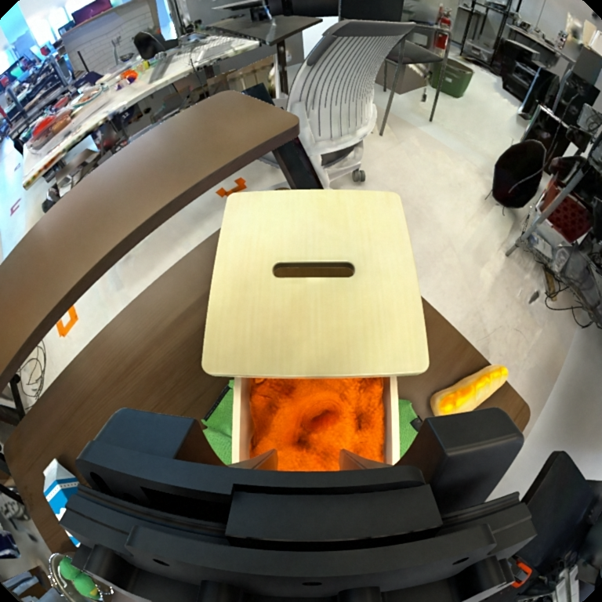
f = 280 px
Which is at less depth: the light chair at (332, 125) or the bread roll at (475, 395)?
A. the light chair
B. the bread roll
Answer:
B. the bread roll
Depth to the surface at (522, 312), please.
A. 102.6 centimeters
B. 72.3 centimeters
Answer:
A. 102.6 centimeters
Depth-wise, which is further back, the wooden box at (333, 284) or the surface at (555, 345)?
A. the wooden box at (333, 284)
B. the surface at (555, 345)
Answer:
B. the surface at (555, 345)
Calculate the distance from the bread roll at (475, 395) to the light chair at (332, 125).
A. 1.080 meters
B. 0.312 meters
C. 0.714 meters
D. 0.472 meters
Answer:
C. 0.714 meters
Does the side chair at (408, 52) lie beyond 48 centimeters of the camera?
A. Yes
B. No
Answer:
A. Yes
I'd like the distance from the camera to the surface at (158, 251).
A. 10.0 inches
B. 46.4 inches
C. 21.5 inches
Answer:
B. 46.4 inches
